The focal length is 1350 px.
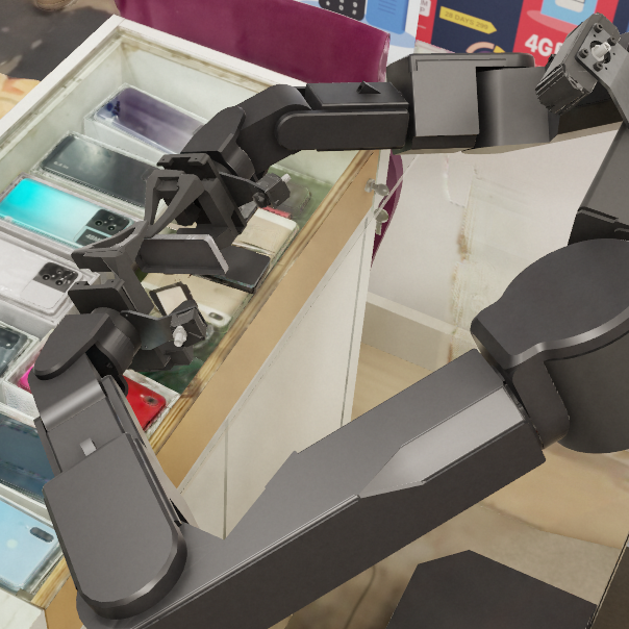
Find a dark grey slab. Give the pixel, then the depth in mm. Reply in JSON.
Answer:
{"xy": [161, 256], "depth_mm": 1389}

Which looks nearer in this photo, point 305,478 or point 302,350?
point 305,478

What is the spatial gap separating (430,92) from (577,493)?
1.23m

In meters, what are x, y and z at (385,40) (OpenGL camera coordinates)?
(0.092, 0.353, -1.740)

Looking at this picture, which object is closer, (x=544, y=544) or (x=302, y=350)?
(x=302, y=350)

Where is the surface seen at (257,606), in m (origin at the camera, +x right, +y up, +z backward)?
(-0.039, -0.202, -0.939)

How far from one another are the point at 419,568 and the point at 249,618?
1.18 meters

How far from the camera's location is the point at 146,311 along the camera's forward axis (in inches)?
49.99

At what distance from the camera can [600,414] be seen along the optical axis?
941mm

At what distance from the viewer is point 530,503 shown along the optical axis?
8.152 feet

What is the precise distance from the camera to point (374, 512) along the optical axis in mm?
929

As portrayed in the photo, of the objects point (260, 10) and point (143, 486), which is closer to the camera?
point (143, 486)

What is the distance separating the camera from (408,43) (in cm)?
219.6

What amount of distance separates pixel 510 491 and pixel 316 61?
1.02 m

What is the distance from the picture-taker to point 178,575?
92.6 centimetres

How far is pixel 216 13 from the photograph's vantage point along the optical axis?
6.035ft

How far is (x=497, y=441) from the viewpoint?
932 millimetres

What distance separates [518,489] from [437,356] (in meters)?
0.31
